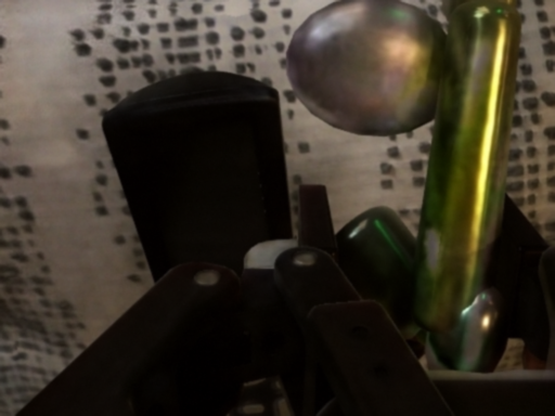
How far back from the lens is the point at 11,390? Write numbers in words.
Three hundred forty-eight millimetres

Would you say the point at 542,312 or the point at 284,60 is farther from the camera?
The point at 284,60

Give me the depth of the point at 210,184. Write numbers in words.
Two hundred thirty-nine millimetres

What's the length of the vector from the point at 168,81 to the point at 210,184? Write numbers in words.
Forty millimetres

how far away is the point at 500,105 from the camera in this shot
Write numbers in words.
One hundred thirty millimetres

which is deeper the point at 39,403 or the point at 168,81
The point at 168,81

